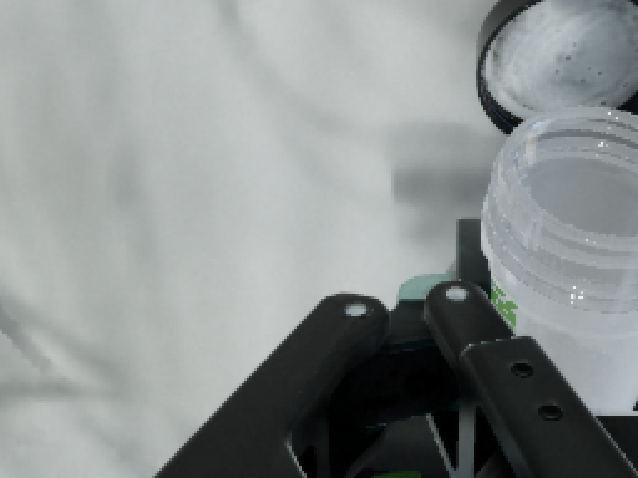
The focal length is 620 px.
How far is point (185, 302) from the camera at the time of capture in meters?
0.264

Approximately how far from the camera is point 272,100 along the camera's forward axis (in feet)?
0.597

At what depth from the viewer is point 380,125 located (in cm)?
18.2

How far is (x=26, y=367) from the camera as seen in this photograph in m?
0.315

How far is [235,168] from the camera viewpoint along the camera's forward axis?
205 millimetres

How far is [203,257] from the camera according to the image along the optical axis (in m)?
0.242

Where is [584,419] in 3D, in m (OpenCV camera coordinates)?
(0.035, 0.022, 0.079)

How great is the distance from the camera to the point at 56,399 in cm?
33.5

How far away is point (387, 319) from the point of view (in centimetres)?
11.5

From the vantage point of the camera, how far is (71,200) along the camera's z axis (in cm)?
22.8
